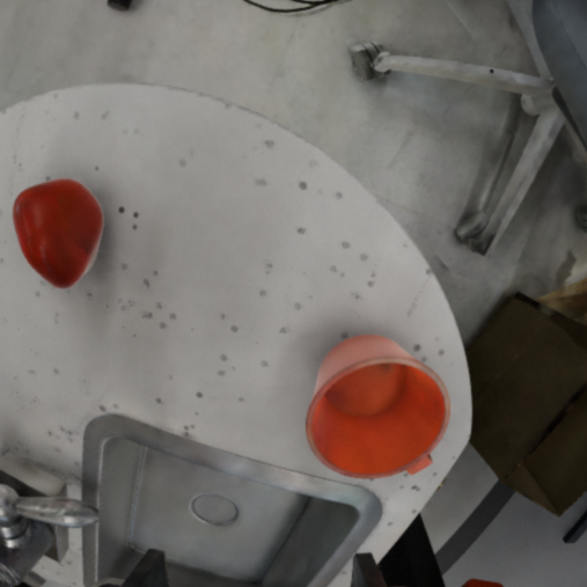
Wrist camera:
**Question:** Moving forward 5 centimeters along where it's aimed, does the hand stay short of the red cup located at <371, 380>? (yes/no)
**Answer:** no

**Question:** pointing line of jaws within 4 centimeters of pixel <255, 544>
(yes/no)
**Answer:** no

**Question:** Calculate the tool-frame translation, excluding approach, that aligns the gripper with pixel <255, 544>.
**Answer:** 1.6 centimeters to the left; 8.6 centimeters down

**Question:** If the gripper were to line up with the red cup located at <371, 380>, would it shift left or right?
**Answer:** right

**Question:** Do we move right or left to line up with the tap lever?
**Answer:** left

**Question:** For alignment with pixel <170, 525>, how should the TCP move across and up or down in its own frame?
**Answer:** 9.3 centimeters to the left; 6.8 centimeters down

